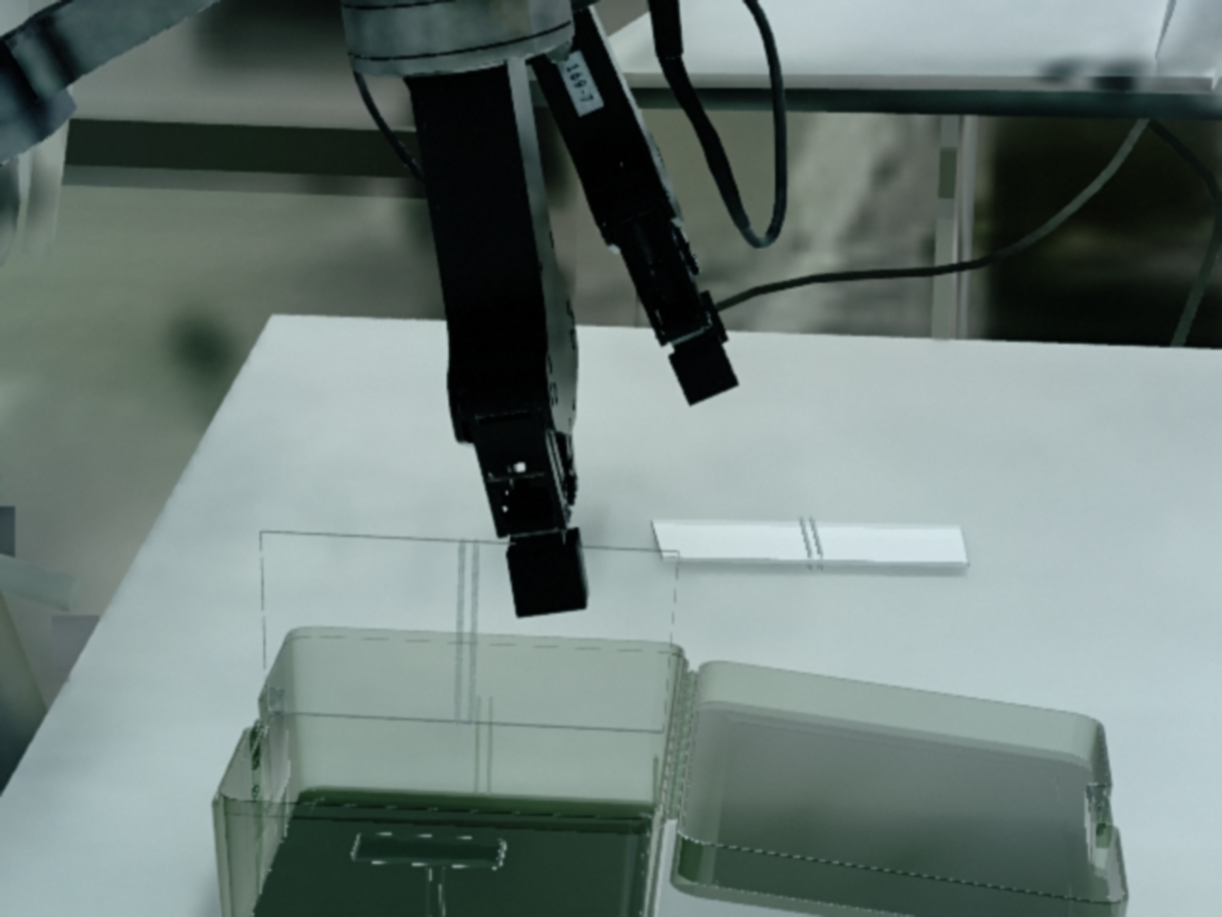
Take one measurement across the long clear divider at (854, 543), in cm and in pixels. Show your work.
Physical size ≈ 10.5 cm
Endpoints: (656, 543), (964, 543)
Apparent size = 964 - 656 = 308 px
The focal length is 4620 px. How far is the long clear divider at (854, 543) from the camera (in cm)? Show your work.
Distance from the camera = focal length · physical size / apparent size = 4620 · 10.5 / 308 = 157.5 cm
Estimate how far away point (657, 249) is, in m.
1.500
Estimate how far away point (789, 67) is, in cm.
193.2
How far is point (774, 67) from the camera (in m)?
1.198
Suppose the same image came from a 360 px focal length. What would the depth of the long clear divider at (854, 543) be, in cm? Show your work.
Distance from the camera = focal length · physical size / apparent size = 360 · 10.5 / 308 = 12.3 cm
